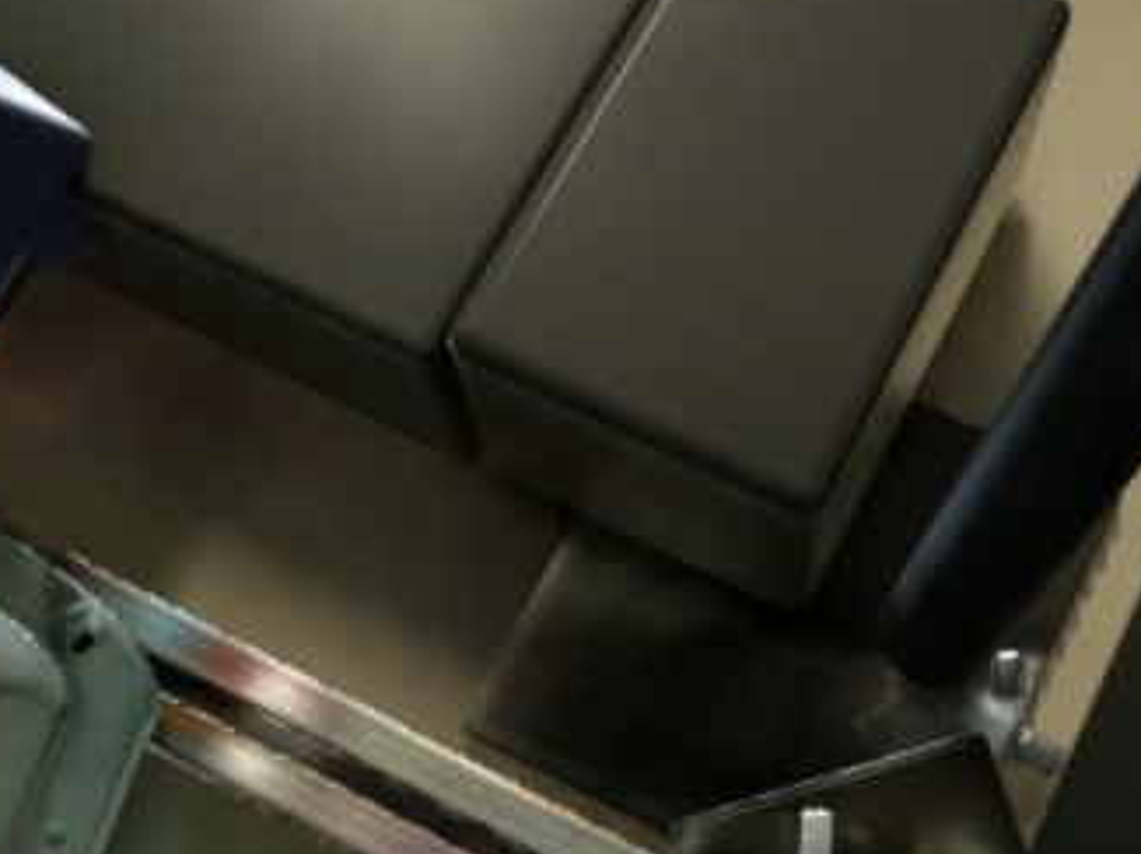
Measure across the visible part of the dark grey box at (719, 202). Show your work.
Physical size: about 12.7 cm
Edge pixels: (571, 128), (949, 318)
Apparent size = sqrt((949 - 571)^2 + (318 - 128)^2) = 423 px
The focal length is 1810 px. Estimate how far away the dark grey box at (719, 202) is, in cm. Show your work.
Depth = focal length * physical size / apparent size = 1810 * 12.7 / 423 = 54.3 cm
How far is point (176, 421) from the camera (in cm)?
58.7
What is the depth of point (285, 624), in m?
0.566
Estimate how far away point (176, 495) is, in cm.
57.9
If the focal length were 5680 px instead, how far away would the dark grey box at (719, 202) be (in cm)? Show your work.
Depth = focal length * physical size / apparent size = 5680 * 12.7 / 423 = 170.5 cm
